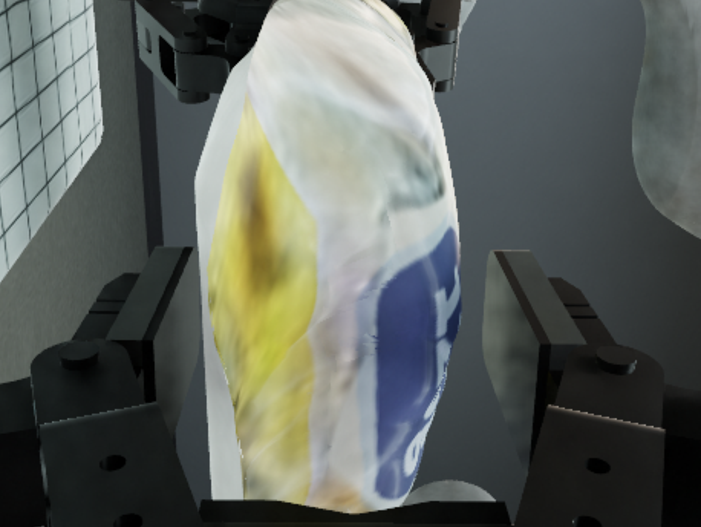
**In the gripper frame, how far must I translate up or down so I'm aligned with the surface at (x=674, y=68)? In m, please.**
Down: 0.024 meters.

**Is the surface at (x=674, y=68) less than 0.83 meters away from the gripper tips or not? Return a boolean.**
True

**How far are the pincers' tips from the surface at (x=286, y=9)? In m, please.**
~0.053 meters.

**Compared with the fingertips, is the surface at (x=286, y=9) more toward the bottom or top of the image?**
Top.

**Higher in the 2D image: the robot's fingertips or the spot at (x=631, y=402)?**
The robot's fingertips.

